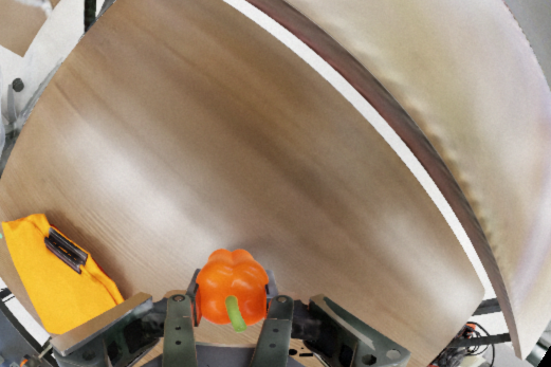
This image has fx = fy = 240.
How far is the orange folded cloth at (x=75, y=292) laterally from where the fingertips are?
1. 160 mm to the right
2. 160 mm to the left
2
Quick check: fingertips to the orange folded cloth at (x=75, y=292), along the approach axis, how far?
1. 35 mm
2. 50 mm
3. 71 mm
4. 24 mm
4
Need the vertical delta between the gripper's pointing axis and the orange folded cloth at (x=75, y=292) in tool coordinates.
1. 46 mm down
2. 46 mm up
1
